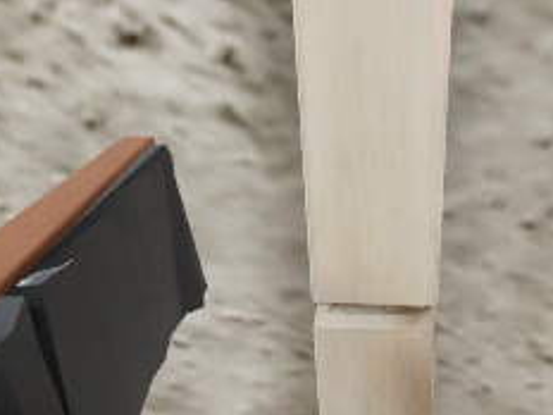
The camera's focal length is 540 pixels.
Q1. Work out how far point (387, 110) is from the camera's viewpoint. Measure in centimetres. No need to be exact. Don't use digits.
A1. nine centimetres

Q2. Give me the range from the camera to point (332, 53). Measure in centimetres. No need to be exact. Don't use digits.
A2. nine centimetres

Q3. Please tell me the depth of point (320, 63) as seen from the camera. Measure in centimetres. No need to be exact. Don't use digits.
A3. nine centimetres

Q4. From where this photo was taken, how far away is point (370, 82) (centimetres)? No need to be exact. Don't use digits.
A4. nine centimetres

